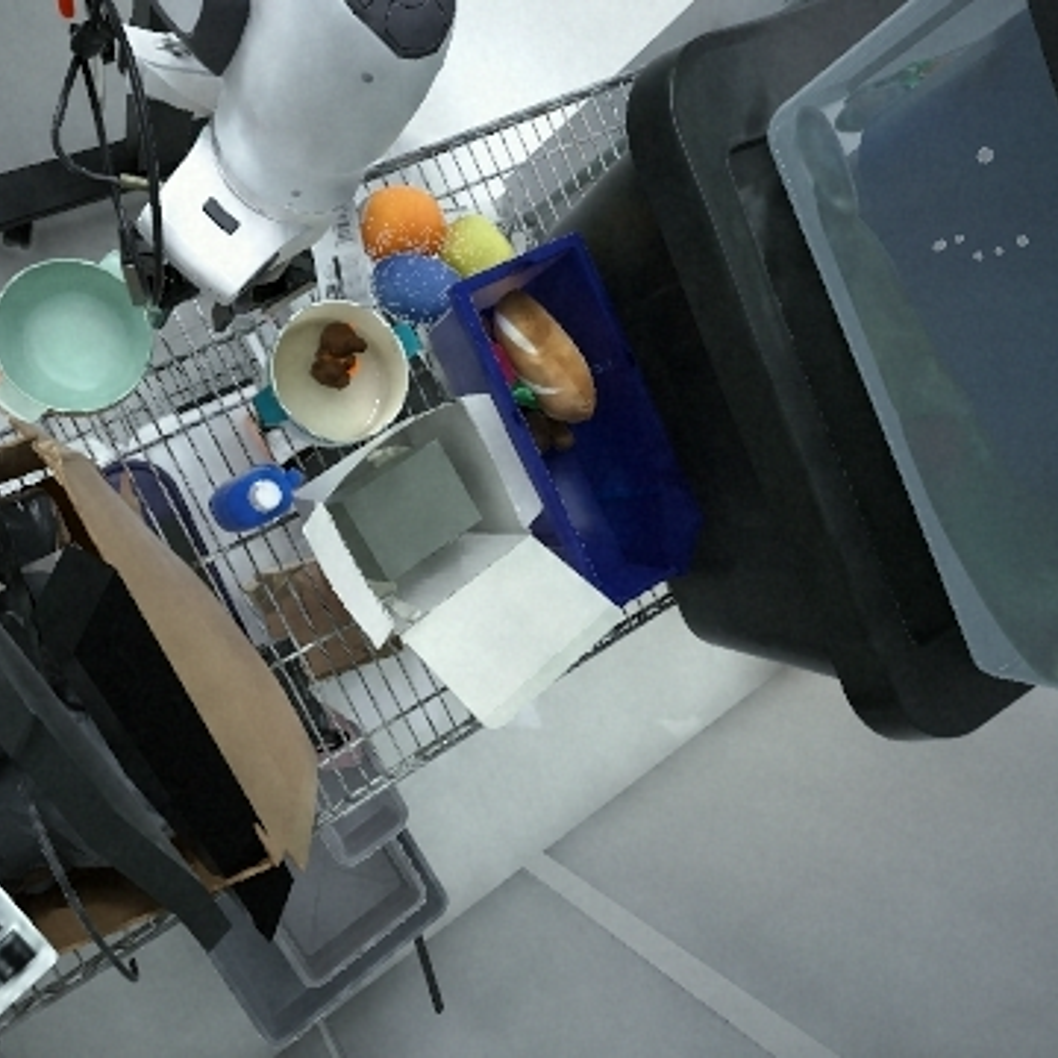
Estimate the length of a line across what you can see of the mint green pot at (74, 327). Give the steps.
Real size ≈ 12.1 cm
Edge pixels: (57, 259), (79, 414)
Size in the image = sqrt((79 - 57)^2 + (414 - 259)^2) = 157 px
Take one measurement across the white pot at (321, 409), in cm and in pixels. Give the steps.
Real size ≈ 13.1 cm
Edge pixels: (308, 443), (364, 308)
Size in the image = sqrt((364 - 308)^2 + (443 - 308)^2) = 146 px
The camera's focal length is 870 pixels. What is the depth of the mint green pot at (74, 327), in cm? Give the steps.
Distance from the camera = focal length * real size / size in the image = 870 * 12.1 / 157 = 67.1 cm
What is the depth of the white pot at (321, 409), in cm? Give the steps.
Distance from the camera = focal length * real size / size in the image = 870 * 13.1 / 146 = 78.1 cm
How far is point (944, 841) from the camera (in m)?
1.222
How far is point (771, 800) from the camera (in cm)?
149.4
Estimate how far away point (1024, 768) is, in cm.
127.8
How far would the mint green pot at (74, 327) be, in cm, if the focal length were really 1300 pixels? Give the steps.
Distance from the camera = focal length * real size / size in the image = 1300 * 12.1 / 157 = 100.2 cm
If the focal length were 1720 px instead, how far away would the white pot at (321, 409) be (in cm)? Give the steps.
Distance from the camera = focal length * real size / size in the image = 1720 * 13.1 / 146 = 154.3 cm
